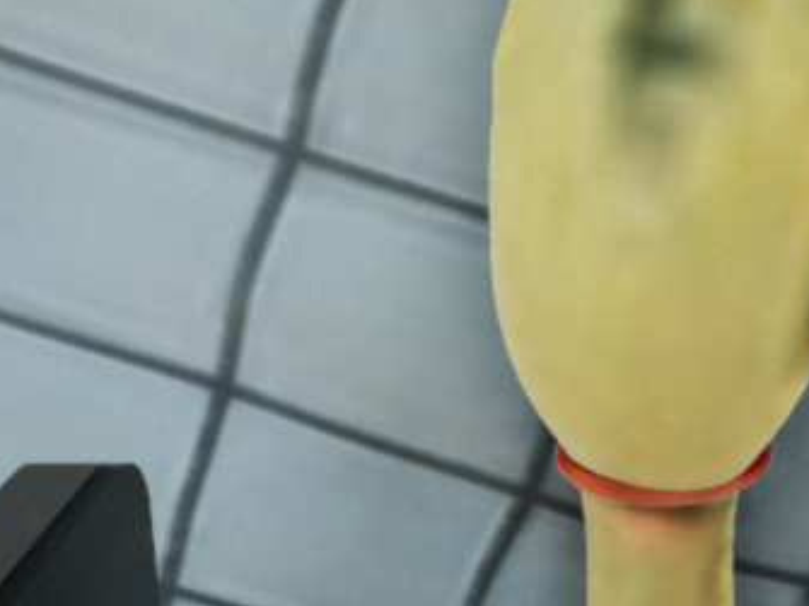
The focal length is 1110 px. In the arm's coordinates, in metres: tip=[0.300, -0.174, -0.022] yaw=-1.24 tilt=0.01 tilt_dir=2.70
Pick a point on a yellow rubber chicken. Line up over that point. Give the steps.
Yellow rubber chicken: pixel (655, 35)
Going straight down, the gripper lands at: (622, 353)
Gap right in the picture ≈ 0.002 m
Gap up in the picture ≈ 0.034 m
Picture right, in the arm's axes = (cos(yaw), sin(yaw)) = (cos(-1.24), sin(-1.24)) = (0.325, -0.946)
Picture up, in the arm's axes = (-sin(yaw), cos(yaw)) = (0.946, 0.325)
Move = gap right × picture right + gap up × picture up = 0.002 × (0.325, -0.946) + 0.034 × (0.946, 0.325) = (0.033, 0.009) m
Goal = tip + move = (0.300, -0.174) + (0.033, 0.009) = (0.333, -0.165) m
Length of the move = √(0.033² + 0.009²) = 0.034 m
Lined up already (within 0.02 m)? 0.034 ≥ 0.02, so no
